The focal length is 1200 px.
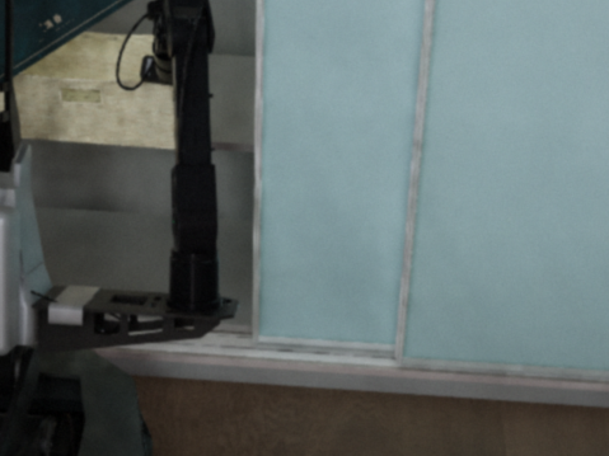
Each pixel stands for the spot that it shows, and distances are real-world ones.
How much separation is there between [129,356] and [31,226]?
2.195ft

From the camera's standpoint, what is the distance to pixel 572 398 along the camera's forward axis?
8.342 ft

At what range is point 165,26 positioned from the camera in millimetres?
1987

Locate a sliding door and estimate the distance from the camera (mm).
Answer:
(338,65), 2262 mm

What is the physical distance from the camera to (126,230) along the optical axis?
2968 mm

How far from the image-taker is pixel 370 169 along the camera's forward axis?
2.363 metres

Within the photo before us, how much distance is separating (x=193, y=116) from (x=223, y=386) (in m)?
0.834

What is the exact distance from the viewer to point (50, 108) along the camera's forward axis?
92.84 inches

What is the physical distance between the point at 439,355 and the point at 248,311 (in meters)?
0.444

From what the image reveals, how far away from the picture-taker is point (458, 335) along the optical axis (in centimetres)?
249.3

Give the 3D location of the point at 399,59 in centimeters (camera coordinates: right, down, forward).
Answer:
(17.7, -31.4, 224.9)

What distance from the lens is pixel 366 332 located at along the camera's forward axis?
254.9cm

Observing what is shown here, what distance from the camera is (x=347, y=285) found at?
2.495 m

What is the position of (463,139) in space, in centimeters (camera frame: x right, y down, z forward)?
(30.0, -16.7, 227.7)
